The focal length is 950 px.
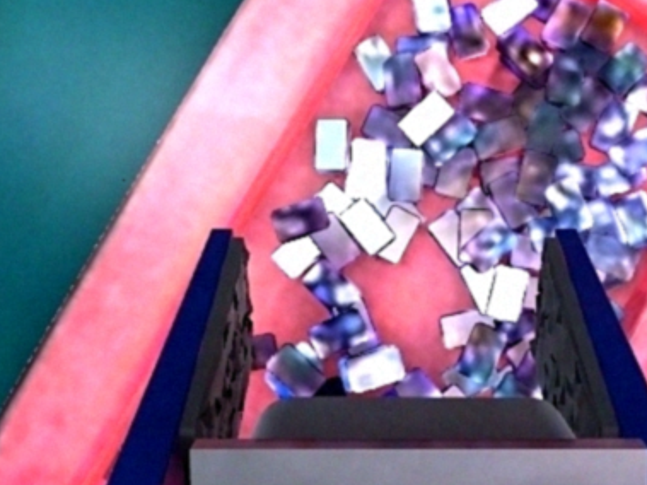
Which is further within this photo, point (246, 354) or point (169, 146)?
point (169, 146)

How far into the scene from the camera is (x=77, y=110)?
26.5cm

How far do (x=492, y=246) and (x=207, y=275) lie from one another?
9.9cm

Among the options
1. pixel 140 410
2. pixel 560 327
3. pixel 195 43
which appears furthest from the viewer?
pixel 195 43

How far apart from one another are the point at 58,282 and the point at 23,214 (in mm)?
21

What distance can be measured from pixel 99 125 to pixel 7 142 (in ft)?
0.084

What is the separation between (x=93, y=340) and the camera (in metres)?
0.229

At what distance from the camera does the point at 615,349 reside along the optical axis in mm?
132

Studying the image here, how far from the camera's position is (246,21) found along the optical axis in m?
0.230

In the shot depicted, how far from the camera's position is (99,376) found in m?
0.228

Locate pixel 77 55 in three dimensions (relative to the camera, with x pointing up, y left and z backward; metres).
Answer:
(0.051, 0.067, -0.266)

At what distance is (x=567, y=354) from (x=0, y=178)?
0.589 ft

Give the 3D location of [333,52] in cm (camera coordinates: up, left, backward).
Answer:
(4.6, -0.3, -22.9)

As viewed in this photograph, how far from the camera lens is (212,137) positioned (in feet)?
0.751

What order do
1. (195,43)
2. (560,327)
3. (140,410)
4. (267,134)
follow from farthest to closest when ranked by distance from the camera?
(195,43), (267,134), (560,327), (140,410)

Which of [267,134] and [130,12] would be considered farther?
[130,12]

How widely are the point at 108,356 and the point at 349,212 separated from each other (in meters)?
0.067

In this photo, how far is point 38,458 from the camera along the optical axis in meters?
0.228

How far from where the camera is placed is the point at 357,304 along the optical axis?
0.234 m

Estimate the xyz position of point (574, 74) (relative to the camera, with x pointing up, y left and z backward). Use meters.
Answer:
(0.042, -0.062, -0.234)

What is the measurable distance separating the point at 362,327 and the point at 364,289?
1.3cm

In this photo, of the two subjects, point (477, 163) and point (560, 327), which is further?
point (477, 163)

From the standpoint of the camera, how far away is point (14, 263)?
26.4 cm
